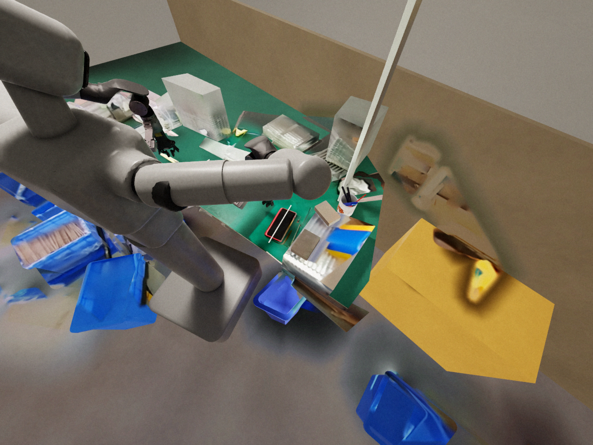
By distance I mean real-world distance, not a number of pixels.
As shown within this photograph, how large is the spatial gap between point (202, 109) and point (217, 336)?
3.902 feet

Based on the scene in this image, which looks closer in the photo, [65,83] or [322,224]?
[65,83]

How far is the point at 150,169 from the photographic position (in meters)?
0.395

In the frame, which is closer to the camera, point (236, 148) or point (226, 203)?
point (226, 203)

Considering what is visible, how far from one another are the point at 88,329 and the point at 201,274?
0.635 metres

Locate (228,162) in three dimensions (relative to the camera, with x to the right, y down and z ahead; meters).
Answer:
(-0.132, -0.116, 0.404)

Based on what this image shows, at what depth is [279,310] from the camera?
982 mm

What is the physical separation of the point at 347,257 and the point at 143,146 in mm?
686

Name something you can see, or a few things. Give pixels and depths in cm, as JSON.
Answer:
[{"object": "red phone", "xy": [278, 232], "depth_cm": 90.6}, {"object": "blue crate", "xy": [126, 303], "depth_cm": 109.7}]

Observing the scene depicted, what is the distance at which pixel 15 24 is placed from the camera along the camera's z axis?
0.290 m

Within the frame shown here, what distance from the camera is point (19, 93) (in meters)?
0.348

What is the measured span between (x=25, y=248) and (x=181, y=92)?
4.242 ft

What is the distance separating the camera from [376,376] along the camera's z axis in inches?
47.04

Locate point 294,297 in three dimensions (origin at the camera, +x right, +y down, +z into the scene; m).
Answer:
(-0.008, 0.367, 1.017)

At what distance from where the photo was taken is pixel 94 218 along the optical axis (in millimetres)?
444

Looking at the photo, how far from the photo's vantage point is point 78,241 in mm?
1227

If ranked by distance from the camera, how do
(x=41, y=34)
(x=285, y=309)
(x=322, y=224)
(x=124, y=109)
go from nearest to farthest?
(x=41, y=34) → (x=322, y=224) → (x=285, y=309) → (x=124, y=109)

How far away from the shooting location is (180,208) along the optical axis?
1.420ft
